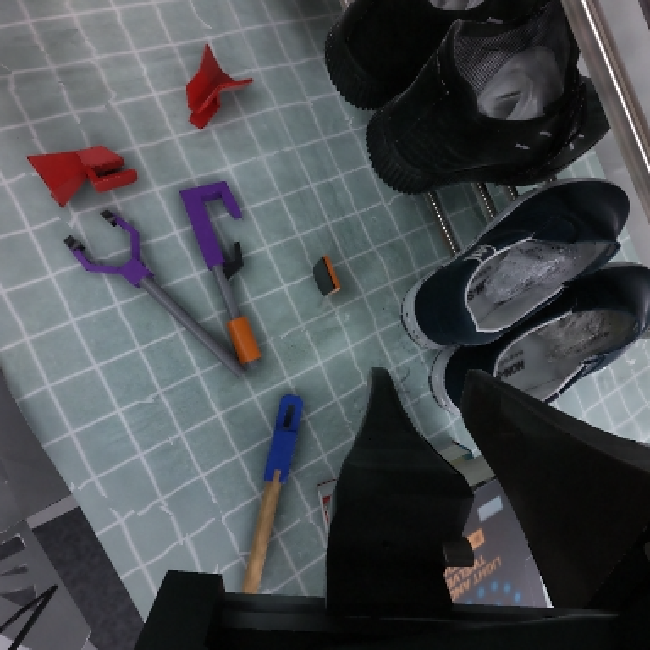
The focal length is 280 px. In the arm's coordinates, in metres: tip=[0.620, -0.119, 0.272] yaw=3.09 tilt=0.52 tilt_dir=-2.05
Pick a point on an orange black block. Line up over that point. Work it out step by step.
Orange black block: at (329, 280)
Going straight down, the gripper lands at: (320, 358)
Error right in the image ≈ -0.004 m
Error up in the image ≈ 0.079 m
Image right, in the arm's axes = (cos(yaw), sin(yaw)) = (cos(3.09), sin(3.09)) = (-0.999, 0.052)
Image up, in the arm's axes = (-sin(yaw), cos(yaw)) = (-0.052, -0.999)
Move = error right × image right + error up × image up = -0.004 × (-0.999, 0.052) + 0.079 × (-0.052, -0.999) = (0.000, -0.079) m
Target = tip + move = (0.620, -0.119) + (0.000, -0.079) = (0.620, -0.198) m
Distance to move = √(0.000² + (-0.079)²) = 0.079 m
Lined up before moving (within 0.02 m)? 0.079 ≥ 0.02, so no
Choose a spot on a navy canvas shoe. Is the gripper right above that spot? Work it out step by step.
Navy canvas shoe: at (549, 261)
Going straight down, the gripper lands at: (320, 358)
Error right in the image ≈ 0.160 m
Error up in the image ≈ 0.091 m
Image right, in the arm's axes = (cos(yaw), sin(yaw)) = (cos(3.09), sin(3.09)) = (-0.999, 0.052)
Image up, in the arm's axes = (-sin(yaw), cos(yaw)) = (-0.052, -0.999)
Move = error right × image right + error up × image up = 0.160 × (-0.999, 0.052) + 0.091 × (-0.052, -0.999) = (-0.165, -0.083) m
Target = tip + move = (0.620, -0.119) + (-0.165, -0.083) = (0.455, -0.202) m
Distance to move = √((-0.165)² + (-0.083)²) = 0.185 m
Lined up (within 0.02 m)? 0.185 ≥ 0.02, so no
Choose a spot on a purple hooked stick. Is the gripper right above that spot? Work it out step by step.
Purple hooked stick: at (236, 327)
Going straight down, the gripper lands at: (320, 358)
Error right in the image ≈ -0.091 m
Error up in the image ≈ 0.029 m
Image right, in the arm's axes = (cos(yaw), sin(yaw)) = (cos(3.09), sin(3.09)) = (-0.999, 0.052)
Image up, in the arm's axes = (-sin(yaw), cos(yaw)) = (-0.052, -0.999)
Move = error right × image right + error up × image up = -0.091 × (-0.999, 0.052) + 0.029 × (-0.052, -0.999) = (0.089, -0.034) m
Target = tip + move = (0.620, -0.119) + (0.089, -0.034) = (0.709, -0.153) m
Distance to move = √(0.089² + (-0.034)²) = 0.095 m
Lined up (within 0.02 m)? 0.095 ≥ 0.02, so no
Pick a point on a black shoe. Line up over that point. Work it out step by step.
Black shoe: at (520, 104)
Going straight down, the gripper lands at: (320, 358)
Error right in the image ≈ 0.129 m
Error up in the image ≈ 0.220 m
Image right, in the arm's axes = (cos(yaw), sin(yaw)) = (cos(3.09), sin(3.09)) = (-0.999, 0.052)
Image up, in the arm's axes = (-sin(yaw), cos(yaw)) = (-0.052, -0.999)
Move = error right × image right + error up × image up = 0.129 × (-0.999, 0.052) + 0.220 × (-0.052, -0.999) = (-0.140, -0.213) m
Target = tip + move = (0.620, -0.119) + (-0.140, -0.213) = (0.480, -0.332) m
Distance to move = √((-0.140)² + (-0.213)²) = 0.255 m
Lined up before moving (within 0.02 m)? 0.255 ≥ 0.02, so no
